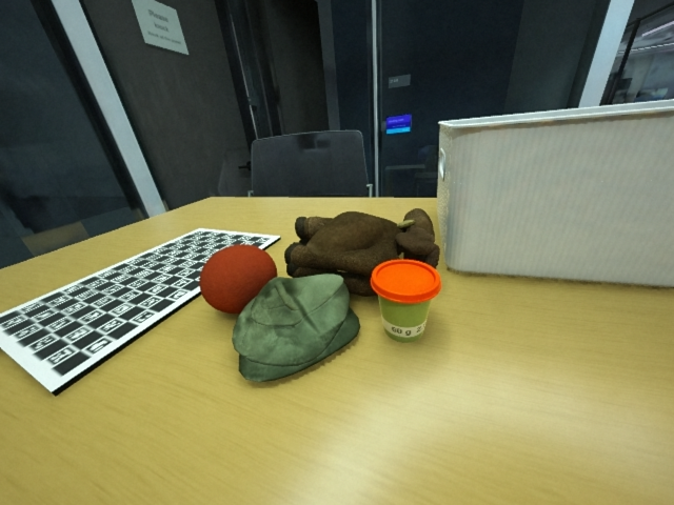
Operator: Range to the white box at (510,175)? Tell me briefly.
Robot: 9.1 inches or so.
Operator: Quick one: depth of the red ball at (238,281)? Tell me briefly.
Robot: Close to 9.3 inches.
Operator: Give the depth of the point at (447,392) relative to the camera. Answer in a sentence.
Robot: I'd estimate 6.8 inches.
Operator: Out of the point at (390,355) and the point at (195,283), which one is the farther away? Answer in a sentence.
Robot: My answer is the point at (195,283).
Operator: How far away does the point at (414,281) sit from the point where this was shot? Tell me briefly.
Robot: Close to 7.8 inches.
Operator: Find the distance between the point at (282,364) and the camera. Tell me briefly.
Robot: Close to 7.6 inches.
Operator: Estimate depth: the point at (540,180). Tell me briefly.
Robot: Depth: 8.9 inches.
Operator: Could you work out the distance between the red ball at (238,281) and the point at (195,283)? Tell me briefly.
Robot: Just about 5.1 inches.
